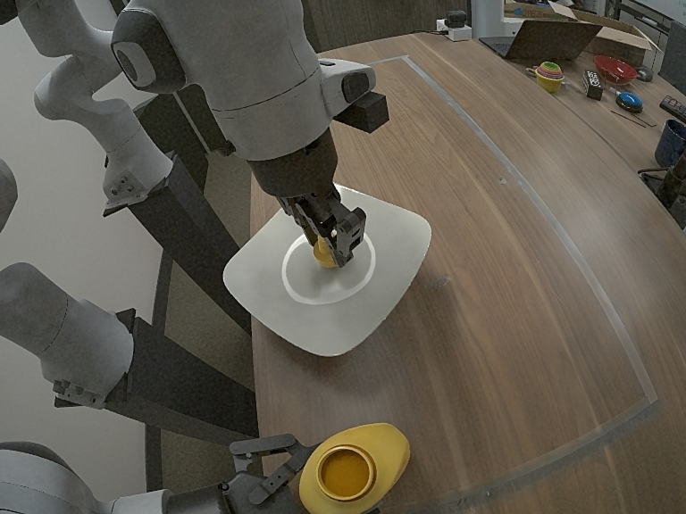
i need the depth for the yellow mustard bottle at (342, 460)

7.7 inches

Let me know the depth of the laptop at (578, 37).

29.3 inches

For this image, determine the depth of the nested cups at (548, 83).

28.5 inches

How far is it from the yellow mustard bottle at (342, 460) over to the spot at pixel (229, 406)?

25.3 inches

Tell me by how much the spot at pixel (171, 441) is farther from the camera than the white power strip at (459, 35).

11.7 inches

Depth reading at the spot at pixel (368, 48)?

38.8 inches

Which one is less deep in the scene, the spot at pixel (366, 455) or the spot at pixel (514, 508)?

the spot at pixel (366, 455)

